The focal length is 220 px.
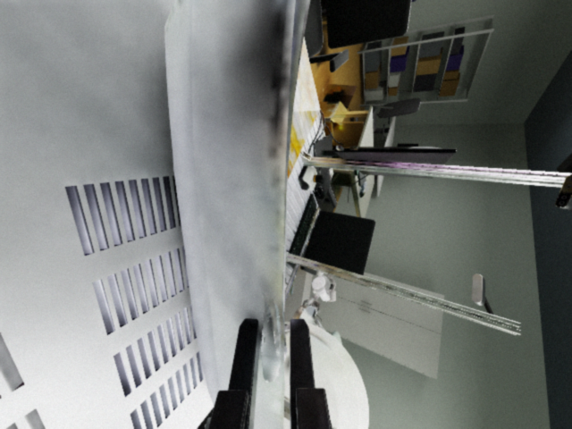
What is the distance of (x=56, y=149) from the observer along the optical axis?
0.333 feet

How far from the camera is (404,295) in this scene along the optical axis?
0.699m

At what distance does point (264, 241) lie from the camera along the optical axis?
0.293ft

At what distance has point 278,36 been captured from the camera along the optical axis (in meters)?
0.068

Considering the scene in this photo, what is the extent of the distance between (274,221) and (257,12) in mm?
69

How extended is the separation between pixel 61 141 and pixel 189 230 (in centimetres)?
7.1

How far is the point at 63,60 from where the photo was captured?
9.8 cm

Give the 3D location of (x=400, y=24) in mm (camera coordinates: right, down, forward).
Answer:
(656, -1085, 1230)

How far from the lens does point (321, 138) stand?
1084 mm

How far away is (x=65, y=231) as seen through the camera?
0.357 ft

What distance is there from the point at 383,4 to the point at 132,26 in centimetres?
165.6

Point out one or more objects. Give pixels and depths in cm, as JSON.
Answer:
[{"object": "black keyboard", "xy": [298, 247], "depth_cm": 103.2}]

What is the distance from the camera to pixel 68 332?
117 millimetres

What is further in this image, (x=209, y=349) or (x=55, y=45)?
(x=209, y=349)

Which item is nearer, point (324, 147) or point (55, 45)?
point (55, 45)

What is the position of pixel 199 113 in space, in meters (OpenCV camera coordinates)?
(-0.036, -0.042, 0.089)

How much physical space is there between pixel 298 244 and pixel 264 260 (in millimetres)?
938

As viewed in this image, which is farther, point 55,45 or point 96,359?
point 96,359
